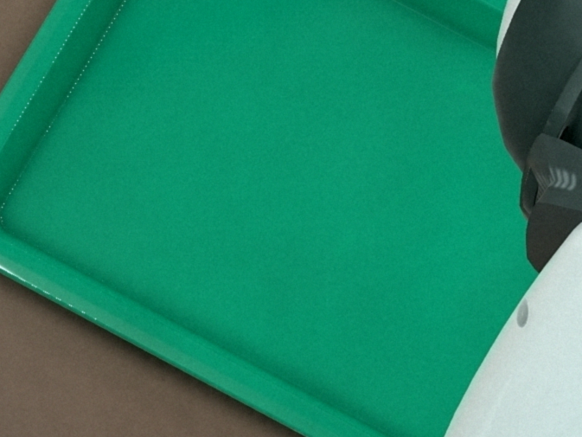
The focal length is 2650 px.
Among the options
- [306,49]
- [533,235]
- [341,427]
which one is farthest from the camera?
[306,49]

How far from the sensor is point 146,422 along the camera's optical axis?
1.348 m

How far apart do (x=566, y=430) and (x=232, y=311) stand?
569 millimetres

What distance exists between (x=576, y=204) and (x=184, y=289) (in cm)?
54.7

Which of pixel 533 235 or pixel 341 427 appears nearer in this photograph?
pixel 533 235

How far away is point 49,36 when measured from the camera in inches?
53.96

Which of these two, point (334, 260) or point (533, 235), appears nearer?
point (533, 235)

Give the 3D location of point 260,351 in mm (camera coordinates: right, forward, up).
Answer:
(-15, 1358, -68)

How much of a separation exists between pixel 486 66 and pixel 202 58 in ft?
0.495

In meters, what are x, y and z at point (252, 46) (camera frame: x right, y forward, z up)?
(-0.021, 1.405, 0.091)

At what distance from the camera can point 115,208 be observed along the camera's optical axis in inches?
54.14

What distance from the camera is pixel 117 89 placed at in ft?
4.572

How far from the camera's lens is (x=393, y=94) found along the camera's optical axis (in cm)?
140.3

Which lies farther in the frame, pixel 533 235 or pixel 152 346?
pixel 152 346

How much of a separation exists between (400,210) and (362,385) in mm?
96

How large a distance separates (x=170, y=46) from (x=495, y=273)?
0.209 meters

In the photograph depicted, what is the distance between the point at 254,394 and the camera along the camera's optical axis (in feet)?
4.343

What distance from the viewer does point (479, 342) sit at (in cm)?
136.7

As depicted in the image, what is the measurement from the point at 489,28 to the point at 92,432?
11.75 inches

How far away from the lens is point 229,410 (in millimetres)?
1352

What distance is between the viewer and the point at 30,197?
1374 mm

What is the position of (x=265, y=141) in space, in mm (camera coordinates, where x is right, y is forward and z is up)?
(-14, 1391, 40)

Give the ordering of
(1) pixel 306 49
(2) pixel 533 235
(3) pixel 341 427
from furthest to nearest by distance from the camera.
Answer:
1. (1) pixel 306 49
2. (3) pixel 341 427
3. (2) pixel 533 235
